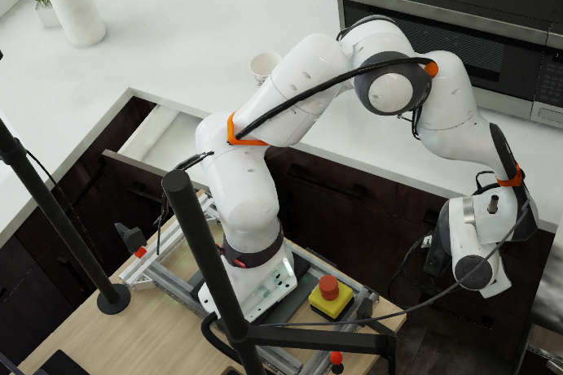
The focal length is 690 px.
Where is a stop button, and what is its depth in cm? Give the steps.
Location: (332, 300)
Opposite edges: (319, 315), (342, 283)
Apparent size = sqrt((342 - 319)**2 + (315 - 283)**2) = 39 px
Actual size ~ 8.3 cm
Depth = focal length * actual size / apparent size = 690 * 8.3 / 39 = 146.8 cm
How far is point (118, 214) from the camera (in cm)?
210.0
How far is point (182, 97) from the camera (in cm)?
188.2
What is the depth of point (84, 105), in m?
1.900
